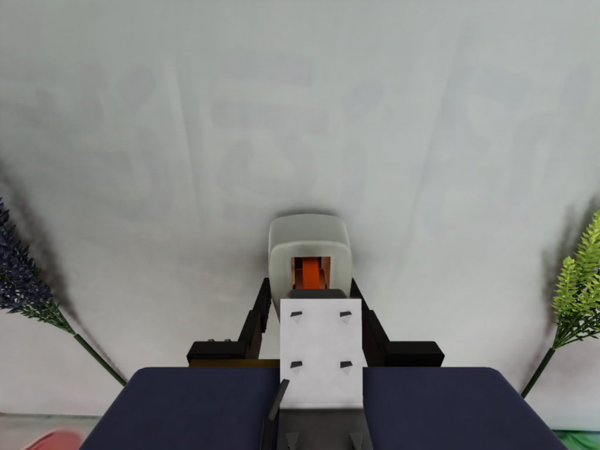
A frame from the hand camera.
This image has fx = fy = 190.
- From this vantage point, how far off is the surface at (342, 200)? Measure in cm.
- 17.8 centimetres
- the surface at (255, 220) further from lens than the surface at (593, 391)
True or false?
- false
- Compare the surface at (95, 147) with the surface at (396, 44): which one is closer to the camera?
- the surface at (396, 44)
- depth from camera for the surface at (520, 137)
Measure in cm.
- 15.8 centimetres
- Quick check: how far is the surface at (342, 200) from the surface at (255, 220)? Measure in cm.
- 8.4 centimetres
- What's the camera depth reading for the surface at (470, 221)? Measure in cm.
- 18.5 centimetres
